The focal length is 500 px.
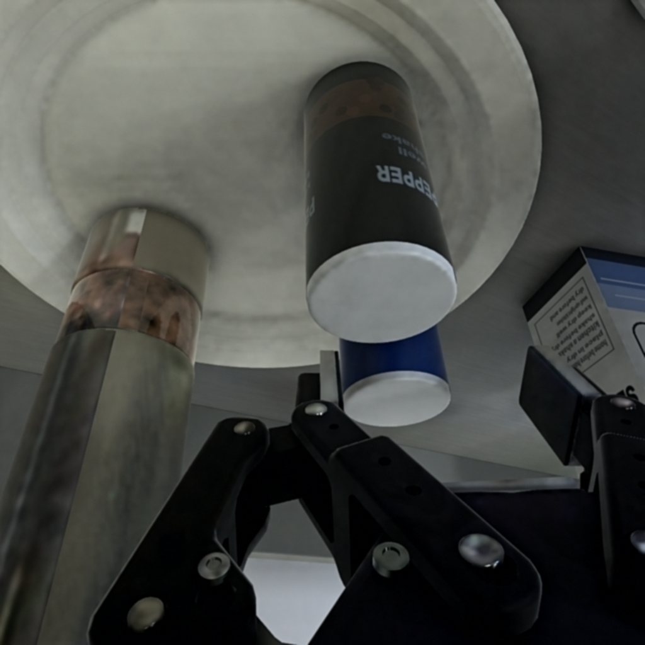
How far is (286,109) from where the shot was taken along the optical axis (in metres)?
0.179

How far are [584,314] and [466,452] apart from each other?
27.2cm

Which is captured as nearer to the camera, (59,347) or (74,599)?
(74,599)

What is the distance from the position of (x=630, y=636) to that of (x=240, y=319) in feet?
0.771

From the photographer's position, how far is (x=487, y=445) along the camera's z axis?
464mm

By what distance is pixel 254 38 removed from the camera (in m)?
0.158

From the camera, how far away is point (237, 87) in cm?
17.2

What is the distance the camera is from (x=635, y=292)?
0.773 ft

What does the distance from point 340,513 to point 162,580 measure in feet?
0.124

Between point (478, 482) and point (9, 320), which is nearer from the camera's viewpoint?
point (478, 482)

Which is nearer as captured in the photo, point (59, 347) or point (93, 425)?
point (93, 425)

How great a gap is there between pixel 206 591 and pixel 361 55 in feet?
0.524

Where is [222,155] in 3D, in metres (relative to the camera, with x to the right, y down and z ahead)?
(-0.039, -0.065, 0.194)

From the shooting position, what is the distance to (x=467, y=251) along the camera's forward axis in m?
0.225

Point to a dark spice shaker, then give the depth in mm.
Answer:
(401,268), 120 mm

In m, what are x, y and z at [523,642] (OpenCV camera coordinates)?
(0.027, 0.043, 0.066)

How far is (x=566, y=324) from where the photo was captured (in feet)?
0.816

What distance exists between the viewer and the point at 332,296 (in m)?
0.128
